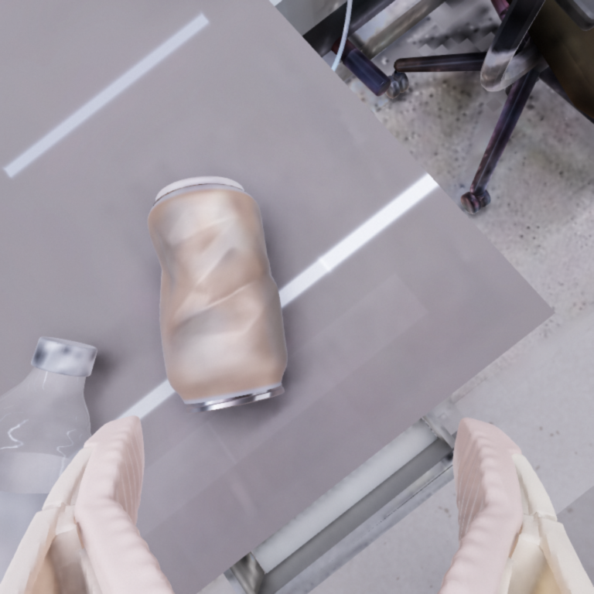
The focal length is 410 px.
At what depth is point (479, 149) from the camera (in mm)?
1153

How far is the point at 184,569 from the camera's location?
249 mm

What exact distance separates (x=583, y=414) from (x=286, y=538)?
31.01 inches

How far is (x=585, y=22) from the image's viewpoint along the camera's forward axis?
18.58 inches

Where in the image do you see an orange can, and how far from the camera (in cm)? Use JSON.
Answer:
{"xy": [233, 333], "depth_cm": 20.1}

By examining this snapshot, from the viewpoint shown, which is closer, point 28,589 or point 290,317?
point 28,589

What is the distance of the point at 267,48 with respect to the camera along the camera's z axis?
0.955ft

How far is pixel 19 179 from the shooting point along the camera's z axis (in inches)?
11.70

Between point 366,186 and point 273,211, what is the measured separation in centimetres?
6.3

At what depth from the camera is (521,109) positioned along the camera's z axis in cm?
101.4

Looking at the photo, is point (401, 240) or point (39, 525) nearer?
point (39, 525)

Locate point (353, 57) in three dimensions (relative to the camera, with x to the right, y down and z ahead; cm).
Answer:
(15.3, -64.2, 111.0)

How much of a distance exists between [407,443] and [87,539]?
35.82 inches

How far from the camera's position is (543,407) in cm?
104.7

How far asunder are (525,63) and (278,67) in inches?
27.45

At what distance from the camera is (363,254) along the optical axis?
26.4 cm

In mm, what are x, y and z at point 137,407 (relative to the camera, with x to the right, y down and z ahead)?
(-103, 71, 266)

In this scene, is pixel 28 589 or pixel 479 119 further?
pixel 479 119
